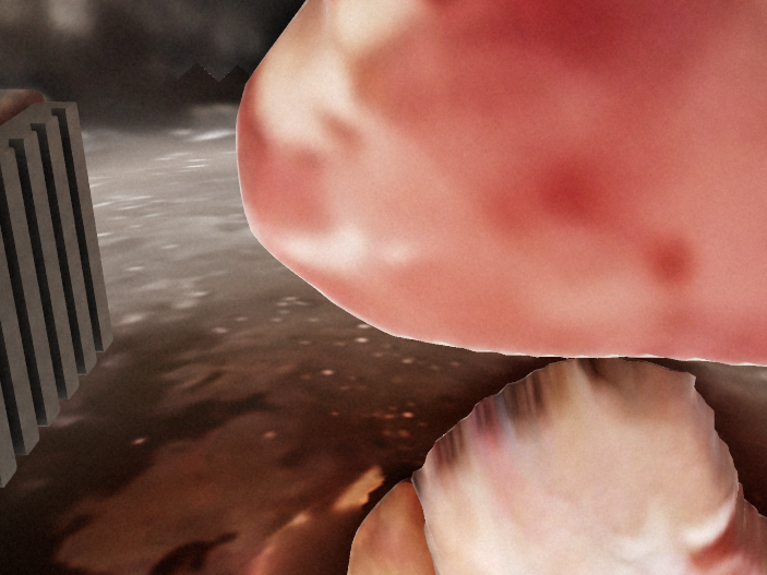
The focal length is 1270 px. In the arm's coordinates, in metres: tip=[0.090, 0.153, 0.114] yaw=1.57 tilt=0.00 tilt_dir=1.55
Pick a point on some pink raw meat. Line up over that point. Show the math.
Pink raw meat: pixel (567, 546)
Spot straight below the gripper: (556, 124)
Offset right in the image: about 0.005 m
Offset up in the image: about -0.137 m
Image right, in the arm's axes = (cos(yaw), sin(yaw)) = (cos(1.57), sin(1.57)) = (0.001, 1.000)
Image up, in the arm's axes = (-sin(yaw), cos(yaw)) = (-1.000, 0.001)
Move = offset right * image right + offset up * image up = 0.005 * (0.001, 1.000) + (-0.137) * (-1.000, 0.001) = (0.137, 0.005) m
Goal = tip + move = (0.090, 0.153) + (0.137, 0.005) = (0.227, 0.158) m
Length of the move = sqrt(0.137^2 + 0.005^2) = 0.137 m
Lined up already (within 0.02 m)? 0.137 >= 0.02, so no
